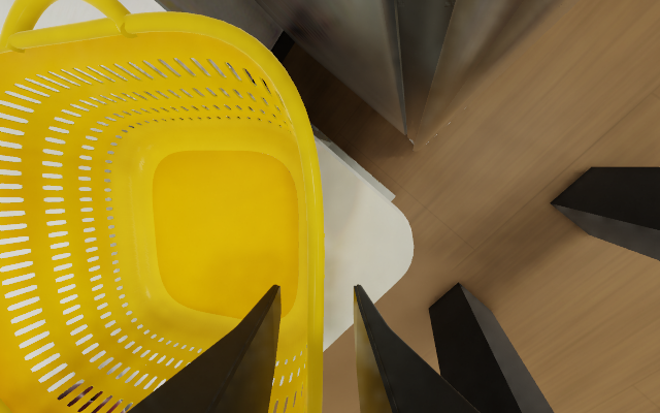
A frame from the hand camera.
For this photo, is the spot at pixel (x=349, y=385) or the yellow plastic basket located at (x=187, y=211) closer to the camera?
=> yellow plastic basket located at (x=187, y=211)
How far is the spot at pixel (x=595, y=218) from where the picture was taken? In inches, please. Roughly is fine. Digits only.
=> 25
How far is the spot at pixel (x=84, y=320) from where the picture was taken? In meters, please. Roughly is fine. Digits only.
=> 0.18
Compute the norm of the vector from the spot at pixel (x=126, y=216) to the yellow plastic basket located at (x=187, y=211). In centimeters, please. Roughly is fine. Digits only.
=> 5
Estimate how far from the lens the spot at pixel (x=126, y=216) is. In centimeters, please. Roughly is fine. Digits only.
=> 19
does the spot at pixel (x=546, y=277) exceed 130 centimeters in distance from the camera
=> no
